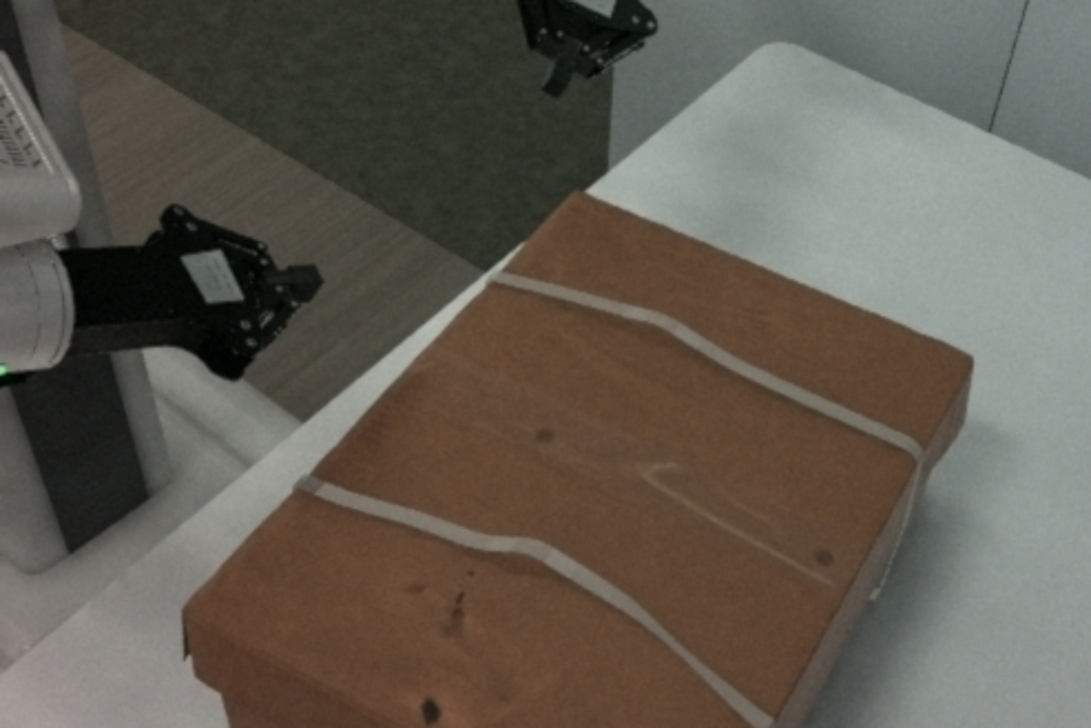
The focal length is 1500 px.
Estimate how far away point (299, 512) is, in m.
0.80
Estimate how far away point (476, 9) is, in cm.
266.6
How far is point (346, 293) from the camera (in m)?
2.16
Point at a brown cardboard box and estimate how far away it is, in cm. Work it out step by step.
Location: (574, 476)
Edges: (356, 422), (829, 673)
Size in the image = √((829 − 356)² + (673 − 422)²) = 535 px
Real size ≈ 29.8 cm
Distance from the camera = focal length × real size ÷ size in the image = 1500 × 29.8 ÷ 535 = 83.6 cm
